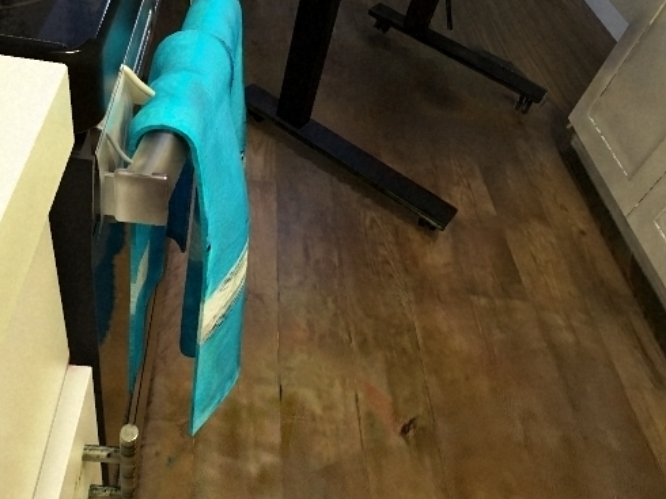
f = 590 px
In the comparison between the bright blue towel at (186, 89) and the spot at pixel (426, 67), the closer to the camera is the bright blue towel at (186, 89).
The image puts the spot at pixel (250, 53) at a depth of 6 feet.
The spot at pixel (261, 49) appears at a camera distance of 6 feet.
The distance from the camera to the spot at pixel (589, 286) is 5 feet.
